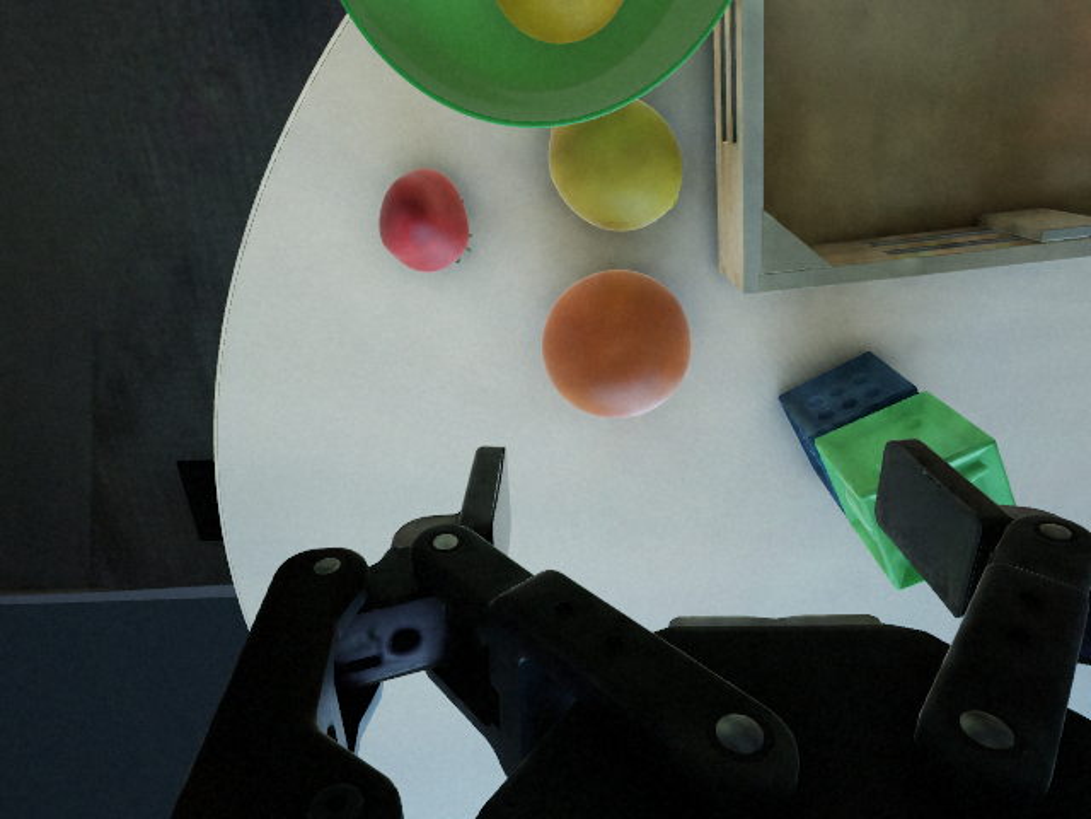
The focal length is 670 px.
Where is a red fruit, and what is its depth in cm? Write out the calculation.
Location: (435, 207)
Edges: (407, 172), (437, 271)
Span in pixels = √((437 − 407)² + (271 − 172)²) = 103 px
Physical span ≈ 4.5 cm
Depth = focal length × physical span ÷ span in pixels = 670 × 4.5 ÷ 103 = 29.3 cm
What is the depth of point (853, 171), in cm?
32.2
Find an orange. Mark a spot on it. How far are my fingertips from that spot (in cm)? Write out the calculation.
Where the fingertips would meet: at (685, 458), depth ≈ 17.0 cm
Orange: at (626, 331), depth ≈ 29.2 cm
Forward = object depth − fingertip depth = 29.2 − 17.0 = 12.2 cm
Right of the fingertips ≈ 0.0 cm
Down from the fingertips ≈ -4.6 cm
Straight-line distance = √(forward² + right² + down²) = √(12.2² + 0.0² + (-4.6)²) = 13.0 cm
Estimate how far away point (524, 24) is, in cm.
27.3
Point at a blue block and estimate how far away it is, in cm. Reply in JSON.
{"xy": [877, 384], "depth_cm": 33.7}
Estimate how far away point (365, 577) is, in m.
0.107
